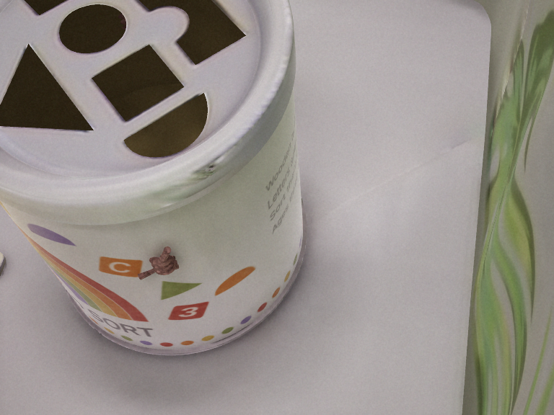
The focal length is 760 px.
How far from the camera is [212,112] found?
1.164 feet

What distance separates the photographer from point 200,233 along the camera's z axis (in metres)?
0.378

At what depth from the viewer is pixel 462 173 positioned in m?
0.565

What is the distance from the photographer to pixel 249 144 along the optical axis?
0.344 meters

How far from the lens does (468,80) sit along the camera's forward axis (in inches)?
23.89

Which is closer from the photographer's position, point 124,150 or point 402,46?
point 124,150

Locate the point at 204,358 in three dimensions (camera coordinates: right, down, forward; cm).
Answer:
(-4.8, 10.1, 50.8)

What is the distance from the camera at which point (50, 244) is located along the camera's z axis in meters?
0.386

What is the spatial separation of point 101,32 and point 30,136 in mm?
144

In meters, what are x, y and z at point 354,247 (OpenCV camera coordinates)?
(0.055, 0.028, 0.541)

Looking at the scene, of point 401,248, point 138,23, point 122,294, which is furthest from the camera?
point 401,248

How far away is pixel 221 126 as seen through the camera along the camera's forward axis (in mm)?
349

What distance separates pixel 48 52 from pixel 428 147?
30.4 centimetres

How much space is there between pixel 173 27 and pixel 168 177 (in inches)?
3.85

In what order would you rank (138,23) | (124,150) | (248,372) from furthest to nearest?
(248,372), (138,23), (124,150)

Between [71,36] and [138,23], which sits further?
[71,36]

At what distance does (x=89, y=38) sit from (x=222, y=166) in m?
0.187

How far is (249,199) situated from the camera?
0.386 metres

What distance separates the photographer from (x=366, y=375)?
0.495m

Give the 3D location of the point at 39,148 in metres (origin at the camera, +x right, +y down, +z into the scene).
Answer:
(-0.109, -0.027, 0.351)

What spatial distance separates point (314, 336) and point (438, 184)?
5.87 inches

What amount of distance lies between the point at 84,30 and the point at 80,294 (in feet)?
0.528

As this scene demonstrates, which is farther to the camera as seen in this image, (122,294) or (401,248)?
(401,248)
